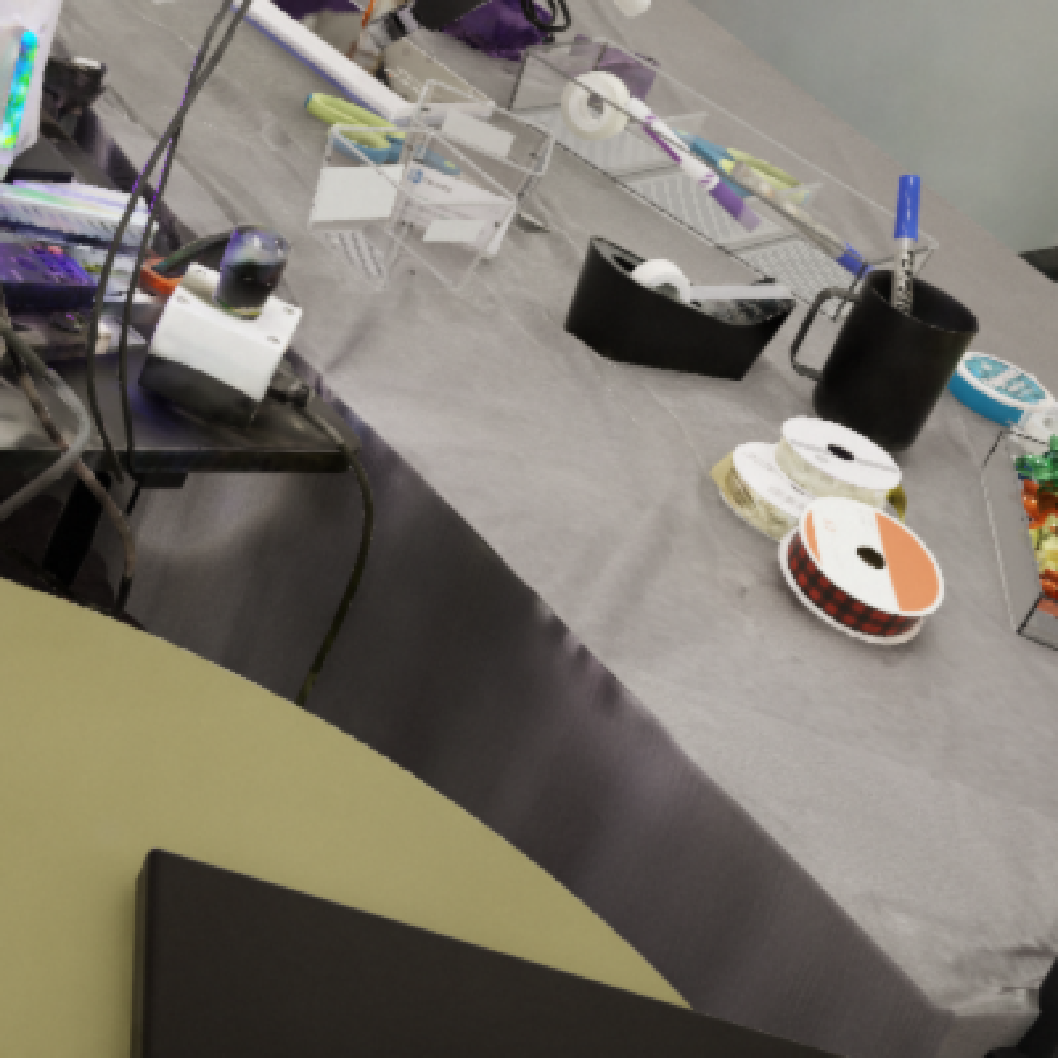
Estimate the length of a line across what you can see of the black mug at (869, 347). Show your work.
True size ≈ 10.6 cm
Edge pixels: (806, 312), (943, 389)
Size in the image = √((943 − 806)² + (389 − 312)²) = 157 px
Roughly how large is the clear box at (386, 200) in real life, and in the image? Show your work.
True size ≈ 12.4 cm
Edge pixels: (322, 162), (481, 258)
Size in the image = √((481 − 322)² + (258 − 162)²) = 186 px
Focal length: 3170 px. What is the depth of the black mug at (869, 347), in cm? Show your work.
Distance = focal length × true size / size in the image = 3170 × 10.6 / 157 = 214.0 cm
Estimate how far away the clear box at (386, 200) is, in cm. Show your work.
Distance = focal length × true size / size in the image = 3170 × 12.4 / 186 = 211.3 cm
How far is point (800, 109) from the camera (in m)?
2.79
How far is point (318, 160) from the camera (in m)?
2.27
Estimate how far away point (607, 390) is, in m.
2.08
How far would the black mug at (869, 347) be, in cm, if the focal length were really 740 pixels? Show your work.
Distance = focal length × true size / size in the image = 740 × 10.6 / 157 = 50.0 cm
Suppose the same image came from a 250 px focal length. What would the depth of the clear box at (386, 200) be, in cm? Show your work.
Distance = focal length × true size / size in the image = 250 × 12.4 / 186 = 16.7 cm
